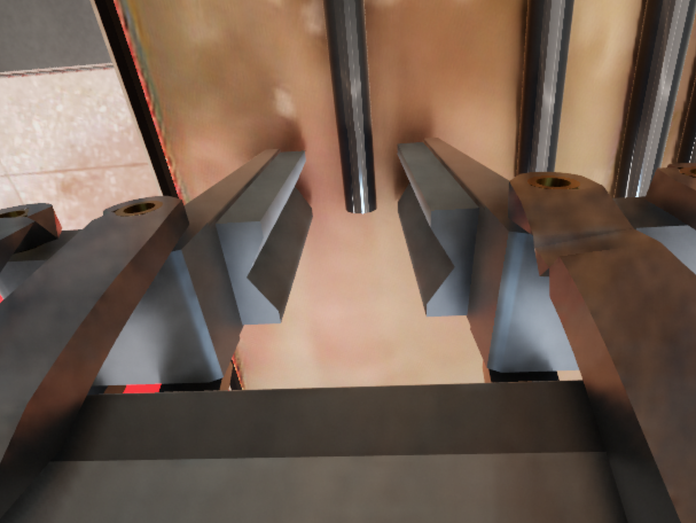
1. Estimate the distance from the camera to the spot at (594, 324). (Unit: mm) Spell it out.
twenty-two millimetres
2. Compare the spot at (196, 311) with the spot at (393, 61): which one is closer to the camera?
the spot at (196, 311)
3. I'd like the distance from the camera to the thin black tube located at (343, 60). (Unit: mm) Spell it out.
ninety-one millimetres
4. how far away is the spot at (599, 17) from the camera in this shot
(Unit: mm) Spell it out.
ninety-four millimetres
